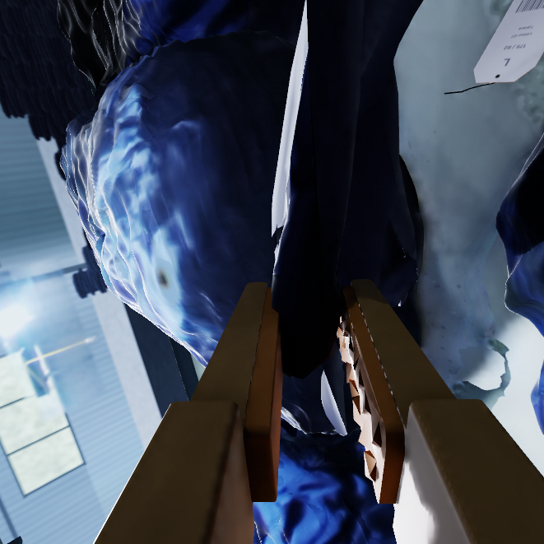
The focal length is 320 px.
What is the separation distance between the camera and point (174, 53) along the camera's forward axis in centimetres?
49.8

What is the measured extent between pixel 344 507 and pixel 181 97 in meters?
0.873

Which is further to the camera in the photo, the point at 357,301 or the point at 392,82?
the point at 392,82

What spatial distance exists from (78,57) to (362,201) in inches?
57.24

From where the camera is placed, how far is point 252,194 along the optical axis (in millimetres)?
500

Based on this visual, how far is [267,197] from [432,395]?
0.481 meters

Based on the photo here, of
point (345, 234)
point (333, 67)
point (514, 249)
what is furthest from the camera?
point (514, 249)

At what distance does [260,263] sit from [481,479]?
17.89 inches

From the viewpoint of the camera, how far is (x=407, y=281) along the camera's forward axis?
29.5 cm

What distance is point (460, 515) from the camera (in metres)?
0.022

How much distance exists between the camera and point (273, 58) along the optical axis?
52.2 cm

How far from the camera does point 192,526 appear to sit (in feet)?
0.074

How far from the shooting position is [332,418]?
9.92 inches

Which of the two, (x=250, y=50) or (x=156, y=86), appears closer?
(x=156, y=86)

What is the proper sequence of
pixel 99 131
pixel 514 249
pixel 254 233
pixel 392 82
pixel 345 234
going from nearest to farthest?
pixel 345 234 < pixel 392 82 < pixel 514 249 < pixel 254 233 < pixel 99 131

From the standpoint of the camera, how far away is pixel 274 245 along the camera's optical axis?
0.469 metres

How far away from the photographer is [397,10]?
126 mm

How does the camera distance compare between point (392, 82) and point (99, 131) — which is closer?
point (392, 82)

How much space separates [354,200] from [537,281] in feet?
0.993

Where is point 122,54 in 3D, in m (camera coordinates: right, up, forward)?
(-0.431, 0.628, 0.923)

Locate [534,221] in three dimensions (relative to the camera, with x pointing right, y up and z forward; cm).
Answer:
(28.5, 5.5, 33.6)

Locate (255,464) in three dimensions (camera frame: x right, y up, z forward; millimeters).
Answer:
(-2, -21, 36)

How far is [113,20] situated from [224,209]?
2.760 ft
